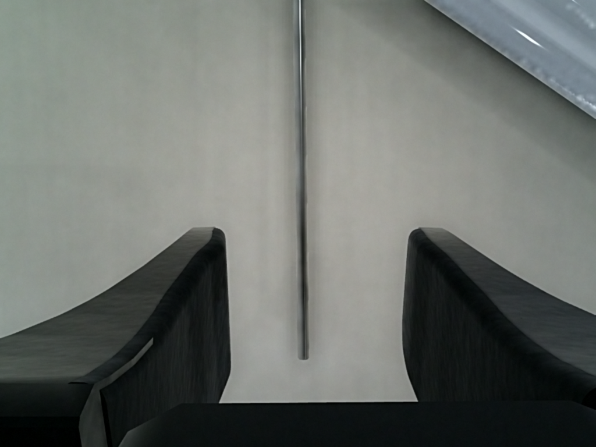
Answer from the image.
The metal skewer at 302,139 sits 5 inches from the camera.
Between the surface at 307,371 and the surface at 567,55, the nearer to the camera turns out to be the surface at 567,55.
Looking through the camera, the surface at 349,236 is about 6 inches away.
